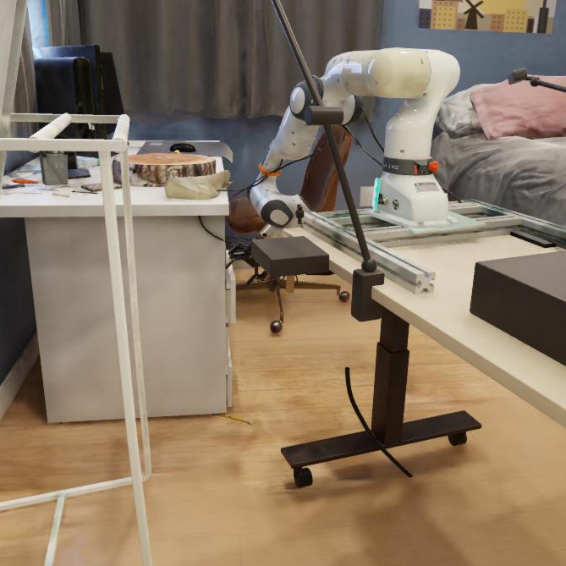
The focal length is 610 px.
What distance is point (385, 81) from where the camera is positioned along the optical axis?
4.336ft

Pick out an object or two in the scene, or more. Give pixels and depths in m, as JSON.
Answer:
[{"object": "grey pen cup", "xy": [58, 172], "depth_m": 1.944}, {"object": "beige cap", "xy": [203, 186], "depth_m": 1.778}]

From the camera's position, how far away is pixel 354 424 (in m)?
2.014

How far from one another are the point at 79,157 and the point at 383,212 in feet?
4.636

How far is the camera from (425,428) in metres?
1.816

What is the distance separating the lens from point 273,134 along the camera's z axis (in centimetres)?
328.2

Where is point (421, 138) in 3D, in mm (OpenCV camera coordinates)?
(324, -337, 1401)

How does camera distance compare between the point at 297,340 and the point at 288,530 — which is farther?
the point at 297,340

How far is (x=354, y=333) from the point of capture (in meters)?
2.685

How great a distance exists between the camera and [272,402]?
2136mm

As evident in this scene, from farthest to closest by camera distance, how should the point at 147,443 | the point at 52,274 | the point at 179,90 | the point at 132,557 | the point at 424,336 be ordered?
1. the point at 179,90
2. the point at 424,336
3. the point at 52,274
4. the point at 147,443
5. the point at 132,557

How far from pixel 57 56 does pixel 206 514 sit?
1.562m

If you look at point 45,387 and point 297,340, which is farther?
point 297,340

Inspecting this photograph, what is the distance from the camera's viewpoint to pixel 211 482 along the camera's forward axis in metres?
1.729

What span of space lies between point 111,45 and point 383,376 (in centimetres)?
218.8

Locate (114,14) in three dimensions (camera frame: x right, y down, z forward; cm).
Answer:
(-80.8, -129.0, 288.8)

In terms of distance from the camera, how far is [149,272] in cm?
184.6

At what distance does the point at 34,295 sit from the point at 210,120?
5.509 ft
